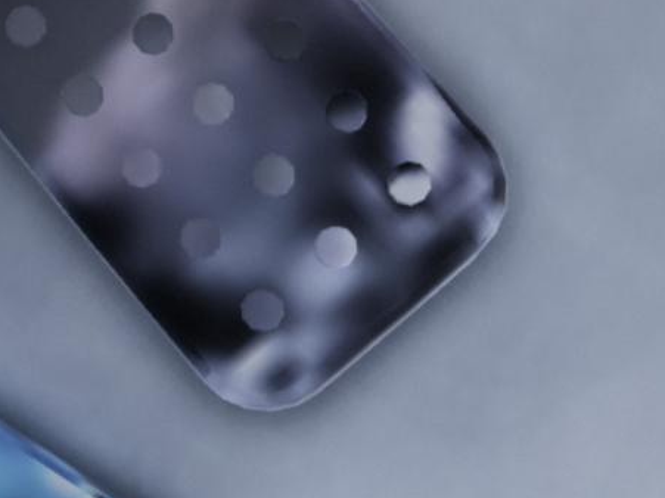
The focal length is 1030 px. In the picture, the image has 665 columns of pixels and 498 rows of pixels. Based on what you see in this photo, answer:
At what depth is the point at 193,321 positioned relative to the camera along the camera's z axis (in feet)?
0.494

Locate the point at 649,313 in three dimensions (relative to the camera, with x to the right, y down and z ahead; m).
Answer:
(0.051, 0.011, 0.169)

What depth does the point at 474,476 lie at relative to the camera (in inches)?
6.51

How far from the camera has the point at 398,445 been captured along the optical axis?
16.6cm

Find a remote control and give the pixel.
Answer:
(267, 180)

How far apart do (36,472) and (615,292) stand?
98mm

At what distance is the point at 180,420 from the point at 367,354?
0.033 m

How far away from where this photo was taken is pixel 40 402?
0.555 feet

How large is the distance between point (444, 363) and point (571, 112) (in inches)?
1.80

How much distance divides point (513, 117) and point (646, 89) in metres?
0.022

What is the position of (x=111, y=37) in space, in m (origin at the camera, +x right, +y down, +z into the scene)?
(-0.034, -0.032, 0.157)

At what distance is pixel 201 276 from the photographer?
151mm

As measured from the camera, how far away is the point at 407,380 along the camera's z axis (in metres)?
0.168

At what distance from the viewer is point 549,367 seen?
168 millimetres

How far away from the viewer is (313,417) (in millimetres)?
167
